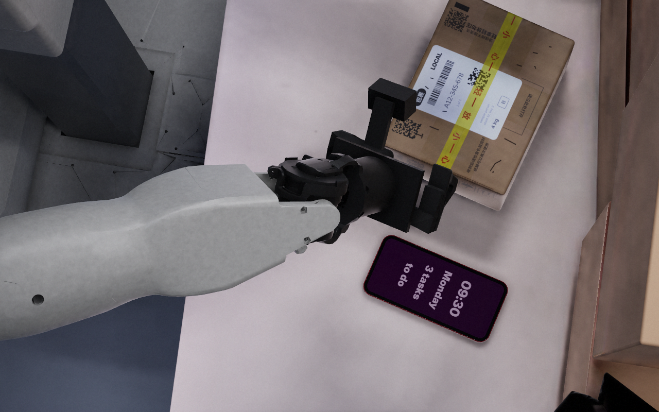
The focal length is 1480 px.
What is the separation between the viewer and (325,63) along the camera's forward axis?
5.840ft

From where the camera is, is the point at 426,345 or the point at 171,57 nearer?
the point at 426,345

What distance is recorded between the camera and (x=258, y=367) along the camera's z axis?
1.72m

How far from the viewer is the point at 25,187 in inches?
87.21

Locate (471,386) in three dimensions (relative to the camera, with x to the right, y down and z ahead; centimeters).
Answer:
(16.3, 20.7, 169.9)

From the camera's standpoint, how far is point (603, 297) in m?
1.43

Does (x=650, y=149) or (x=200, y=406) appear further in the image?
(x=200, y=406)

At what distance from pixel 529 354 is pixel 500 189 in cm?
20.4

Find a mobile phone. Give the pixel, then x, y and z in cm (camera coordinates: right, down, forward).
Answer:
(454, 305), at (14.4, 11.5, 170.8)

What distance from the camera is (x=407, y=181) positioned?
1454 millimetres

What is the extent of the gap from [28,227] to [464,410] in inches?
25.03

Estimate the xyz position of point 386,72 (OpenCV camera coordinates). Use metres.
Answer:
(0.068, -0.159, 1.774)

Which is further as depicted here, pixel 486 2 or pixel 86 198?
pixel 86 198

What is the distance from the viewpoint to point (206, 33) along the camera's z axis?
2.27 m

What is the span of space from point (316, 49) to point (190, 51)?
0.53m

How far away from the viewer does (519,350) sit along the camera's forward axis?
1703 mm

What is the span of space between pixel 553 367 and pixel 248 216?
54.2 centimetres

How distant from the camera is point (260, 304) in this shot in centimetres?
173.0
